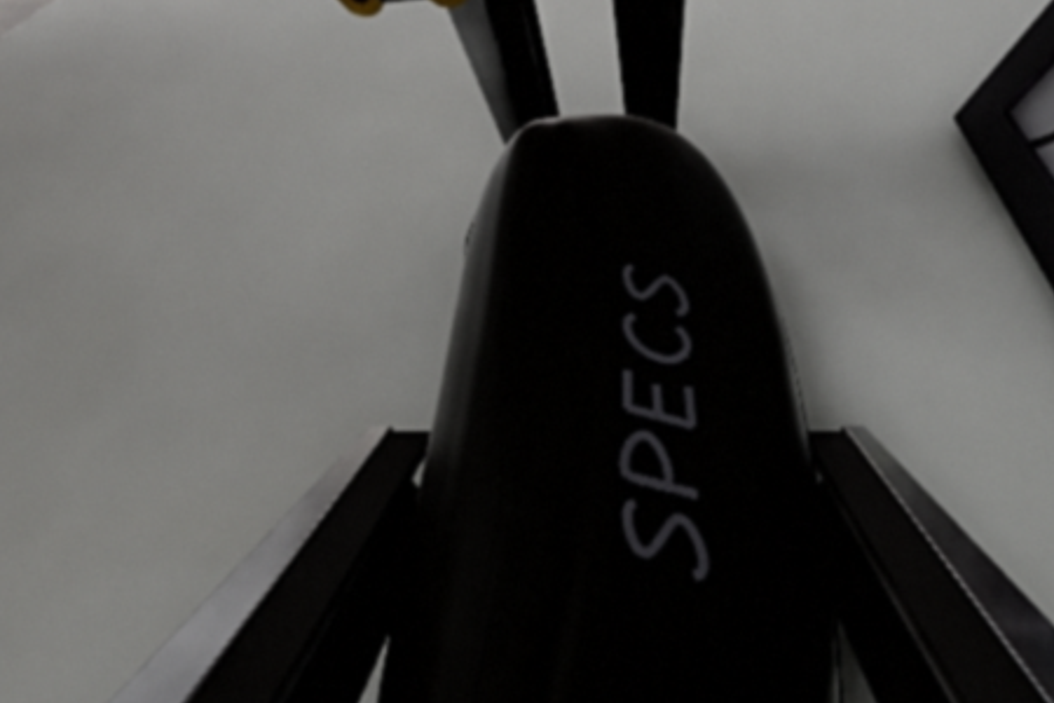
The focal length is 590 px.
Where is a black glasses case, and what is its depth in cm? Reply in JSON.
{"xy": [619, 467], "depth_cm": 8.5}
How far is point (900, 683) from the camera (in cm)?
7.7
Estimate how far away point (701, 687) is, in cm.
7.2
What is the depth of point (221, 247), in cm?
19.4
